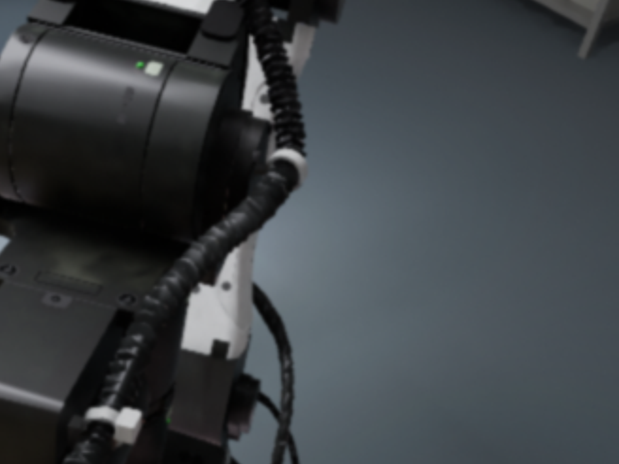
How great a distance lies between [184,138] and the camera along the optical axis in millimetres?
275

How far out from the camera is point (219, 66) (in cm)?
29.2

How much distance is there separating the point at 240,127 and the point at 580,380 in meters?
1.644

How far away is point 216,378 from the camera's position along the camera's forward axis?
537mm

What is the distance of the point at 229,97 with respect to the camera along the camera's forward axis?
29.8 centimetres

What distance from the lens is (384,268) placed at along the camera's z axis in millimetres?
1979

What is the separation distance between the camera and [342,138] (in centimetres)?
238.1

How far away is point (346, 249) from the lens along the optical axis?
201.0 cm

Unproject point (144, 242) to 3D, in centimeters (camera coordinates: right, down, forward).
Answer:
(-5.5, 0.4, 31.0)

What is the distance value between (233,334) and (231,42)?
10.45 inches

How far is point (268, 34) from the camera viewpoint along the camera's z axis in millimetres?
305

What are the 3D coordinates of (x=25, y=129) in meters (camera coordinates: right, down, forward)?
(-0.084, -0.030, 0.278)

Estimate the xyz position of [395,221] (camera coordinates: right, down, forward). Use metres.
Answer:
(0.199, -0.022, 2.128)

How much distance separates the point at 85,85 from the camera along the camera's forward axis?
0.912 feet
